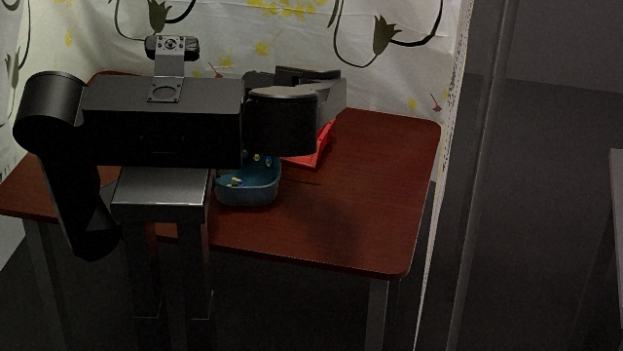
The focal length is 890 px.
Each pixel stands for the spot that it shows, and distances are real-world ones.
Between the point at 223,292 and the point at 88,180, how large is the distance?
131.2 centimetres

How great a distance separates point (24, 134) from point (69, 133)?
0.255 feet

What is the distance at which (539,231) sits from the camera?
124.55 inches

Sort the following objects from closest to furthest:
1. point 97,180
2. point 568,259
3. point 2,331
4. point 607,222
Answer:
point 97,180
point 607,222
point 2,331
point 568,259

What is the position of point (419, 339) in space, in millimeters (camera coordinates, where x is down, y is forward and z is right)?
(510, 2761, 335)

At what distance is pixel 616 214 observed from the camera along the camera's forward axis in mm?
2112

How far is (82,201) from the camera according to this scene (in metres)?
1.68

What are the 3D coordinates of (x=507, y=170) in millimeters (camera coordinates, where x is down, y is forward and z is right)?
(-21, 3437, 760)

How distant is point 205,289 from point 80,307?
1375 mm

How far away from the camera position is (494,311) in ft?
9.38

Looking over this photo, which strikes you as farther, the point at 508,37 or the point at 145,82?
the point at 145,82

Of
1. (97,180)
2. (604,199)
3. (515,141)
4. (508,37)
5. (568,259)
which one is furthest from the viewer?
(515,141)

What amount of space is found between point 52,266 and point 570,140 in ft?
7.21

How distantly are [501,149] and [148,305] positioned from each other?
221.7 cm

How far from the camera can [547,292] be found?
2.93 meters

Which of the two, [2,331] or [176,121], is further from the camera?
[2,331]

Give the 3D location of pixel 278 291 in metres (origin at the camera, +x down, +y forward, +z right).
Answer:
(0.379, 2.912, -0.107)

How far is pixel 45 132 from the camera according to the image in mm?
1503

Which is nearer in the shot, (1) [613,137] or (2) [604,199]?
(2) [604,199]

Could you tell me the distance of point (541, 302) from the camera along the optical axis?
2.89m

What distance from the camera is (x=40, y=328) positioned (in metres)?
2.77

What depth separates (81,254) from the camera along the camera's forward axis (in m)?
1.83

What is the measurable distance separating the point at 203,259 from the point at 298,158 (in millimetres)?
706
